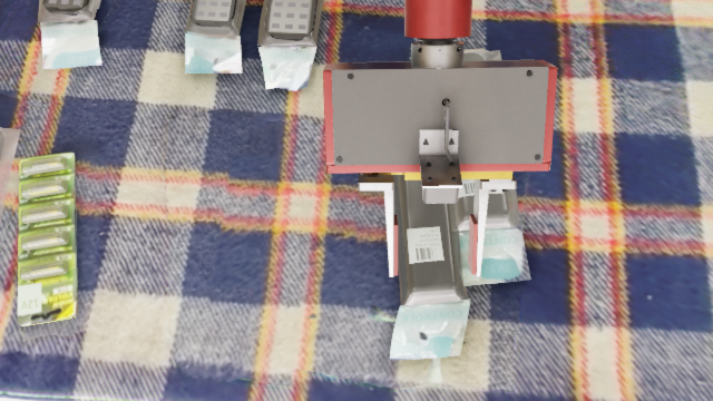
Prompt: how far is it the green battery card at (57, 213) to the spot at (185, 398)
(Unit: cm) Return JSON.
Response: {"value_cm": 19.4}

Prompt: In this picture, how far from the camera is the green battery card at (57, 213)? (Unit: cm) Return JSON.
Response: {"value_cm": 61.2}

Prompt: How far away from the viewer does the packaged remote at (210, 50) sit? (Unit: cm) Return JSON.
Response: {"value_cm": 66.7}

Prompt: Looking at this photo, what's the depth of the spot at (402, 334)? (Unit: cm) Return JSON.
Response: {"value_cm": 56.3}

